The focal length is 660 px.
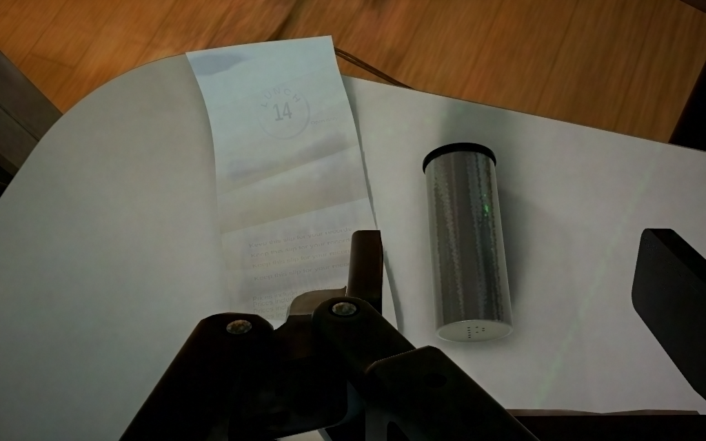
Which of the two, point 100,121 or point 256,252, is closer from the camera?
point 256,252

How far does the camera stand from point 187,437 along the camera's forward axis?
88 mm

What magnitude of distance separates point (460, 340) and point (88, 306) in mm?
185

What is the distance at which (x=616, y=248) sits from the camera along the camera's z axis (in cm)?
29.3

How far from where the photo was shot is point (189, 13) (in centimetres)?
140.7

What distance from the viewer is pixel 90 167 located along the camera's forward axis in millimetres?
371

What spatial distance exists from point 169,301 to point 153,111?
0.120m

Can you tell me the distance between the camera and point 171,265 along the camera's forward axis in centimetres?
33.2

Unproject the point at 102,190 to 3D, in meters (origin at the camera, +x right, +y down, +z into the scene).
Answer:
(-0.138, -0.016, 0.362)

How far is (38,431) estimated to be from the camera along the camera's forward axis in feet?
1.002

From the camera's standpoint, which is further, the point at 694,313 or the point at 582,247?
the point at 582,247

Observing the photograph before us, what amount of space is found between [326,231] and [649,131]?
0.943 m

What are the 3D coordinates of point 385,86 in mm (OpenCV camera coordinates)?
(18, -73, 357)

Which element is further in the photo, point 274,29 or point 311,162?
point 274,29

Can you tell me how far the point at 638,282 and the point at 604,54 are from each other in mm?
1134

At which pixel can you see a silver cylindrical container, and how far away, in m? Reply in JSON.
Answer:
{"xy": [453, 211], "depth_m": 0.280}

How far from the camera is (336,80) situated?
0.355 metres

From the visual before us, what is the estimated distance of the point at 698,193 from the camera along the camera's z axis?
0.297 meters
